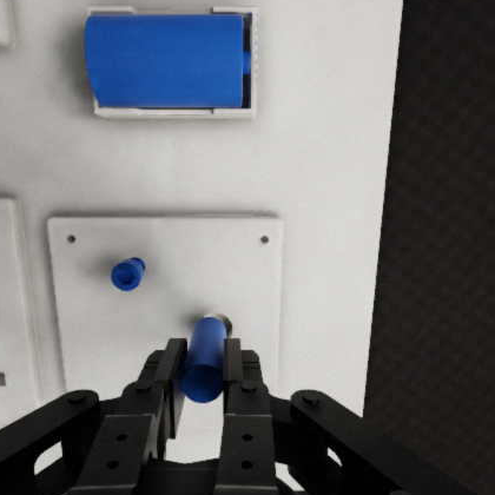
How far are the gripper fingertips from the large blue cylinder located at <184, 58> (m)? No need to be exact. Return JSON. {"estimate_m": 0.12}
How far are the gripper fingertips from the small blue cylinder located at <123, 279> (m)? No need to be exact. Return JSON. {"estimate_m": 0.05}
